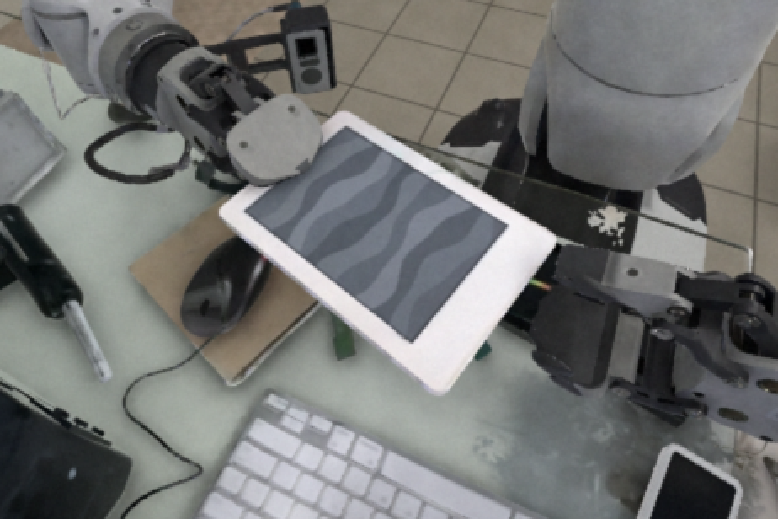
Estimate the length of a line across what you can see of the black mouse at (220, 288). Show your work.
Real size ≈ 5.8 cm
Edges: (197, 270), (248, 311)
Apparent size = √((248 − 197)² + (311 − 270)²) = 65 px
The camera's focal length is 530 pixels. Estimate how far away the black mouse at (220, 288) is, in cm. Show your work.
Distance = focal length × real size ÷ apparent size = 530 × 5.8 ÷ 65 = 47.3 cm
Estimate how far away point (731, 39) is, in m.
0.489
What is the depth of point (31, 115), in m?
0.565
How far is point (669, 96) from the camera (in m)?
0.553
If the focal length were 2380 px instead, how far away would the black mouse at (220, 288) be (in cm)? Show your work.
Distance = focal length × real size ÷ apparent size = 2380 × 5.8 ÷ 65 = 212.4 cm
